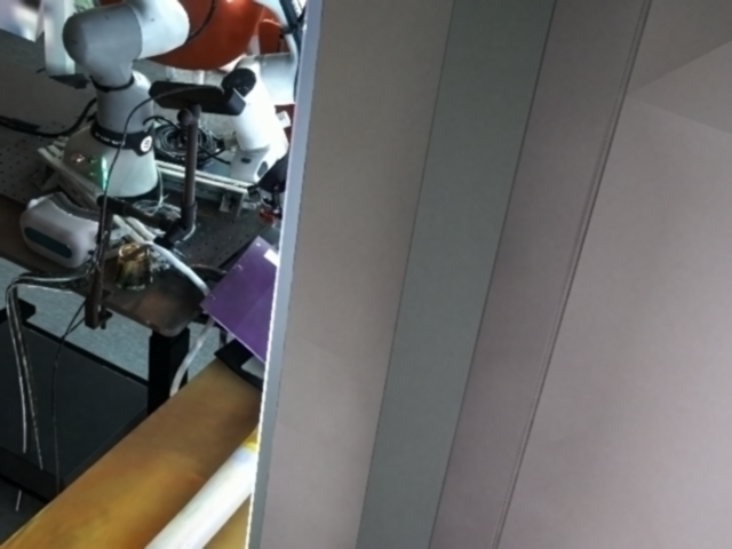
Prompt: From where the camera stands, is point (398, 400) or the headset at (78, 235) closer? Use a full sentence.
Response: Comparing point (398, 400) and the headset at (78, 235), the smaller distance from the camera belongs to point (398, 400).

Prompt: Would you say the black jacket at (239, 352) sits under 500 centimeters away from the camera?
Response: Yes

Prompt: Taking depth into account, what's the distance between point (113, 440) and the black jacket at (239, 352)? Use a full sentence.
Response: As the crow flies, point (113, 440) to the black jacket at (239, 352) is 66 centimeters.

